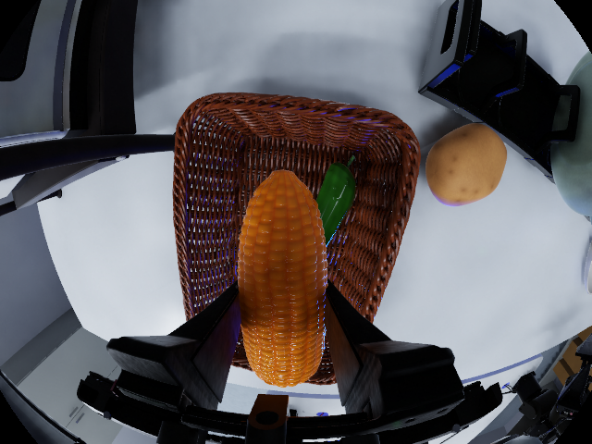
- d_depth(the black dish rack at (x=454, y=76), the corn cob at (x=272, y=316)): 3.9 centimeters.
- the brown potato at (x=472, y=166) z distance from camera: 14.4 centimeters.
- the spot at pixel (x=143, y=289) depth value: 32.2 centimeters.
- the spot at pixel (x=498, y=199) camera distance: 20.1 centimeters.
